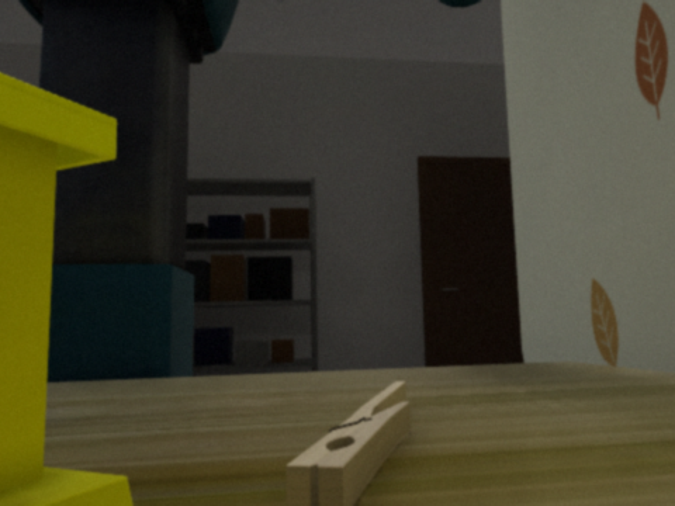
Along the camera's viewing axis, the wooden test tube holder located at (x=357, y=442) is 14.8 cm out.
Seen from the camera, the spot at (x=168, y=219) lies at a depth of 56.3 cm.
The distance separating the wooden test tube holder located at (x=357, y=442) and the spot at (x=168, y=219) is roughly 45.9 cm.
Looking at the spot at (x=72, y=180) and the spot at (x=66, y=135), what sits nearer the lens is the spot at (x=66, y=135).
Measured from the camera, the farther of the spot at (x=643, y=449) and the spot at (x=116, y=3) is the spot at (x=116, y=3).
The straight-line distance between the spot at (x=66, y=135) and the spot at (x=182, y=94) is 56.6 cm.
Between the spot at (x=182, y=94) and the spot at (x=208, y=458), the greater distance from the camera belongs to the spot at (x=182, y=94).
